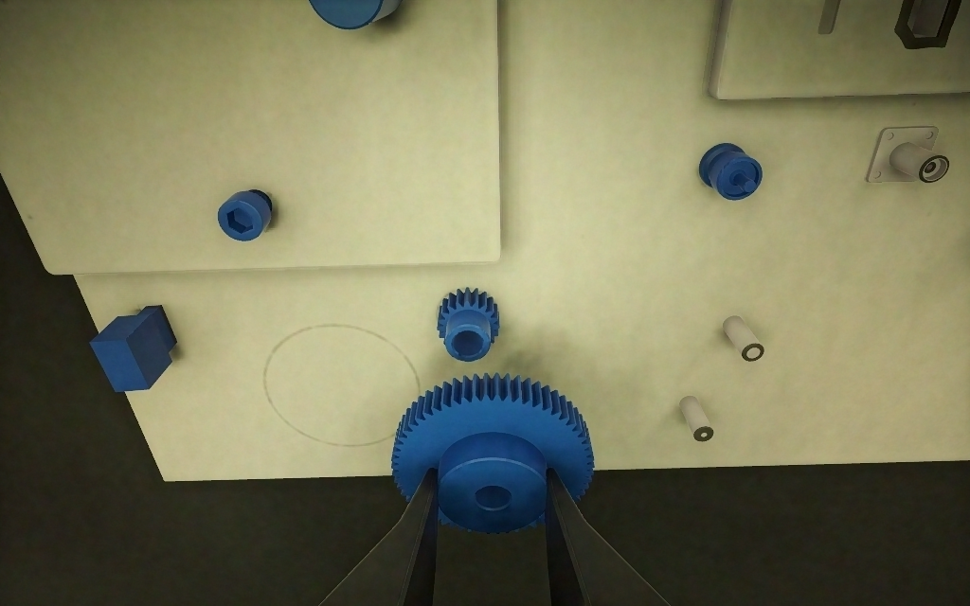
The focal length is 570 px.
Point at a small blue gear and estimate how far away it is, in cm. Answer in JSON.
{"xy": [462, 337], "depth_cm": 20.8}
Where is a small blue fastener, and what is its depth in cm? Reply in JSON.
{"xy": [251, 206], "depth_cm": 16.2}
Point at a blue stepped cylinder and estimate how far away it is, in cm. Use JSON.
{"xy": [731, 184], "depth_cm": 17.5}
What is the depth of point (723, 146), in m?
0.180
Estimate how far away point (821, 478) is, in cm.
26.9
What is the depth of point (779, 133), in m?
0.181
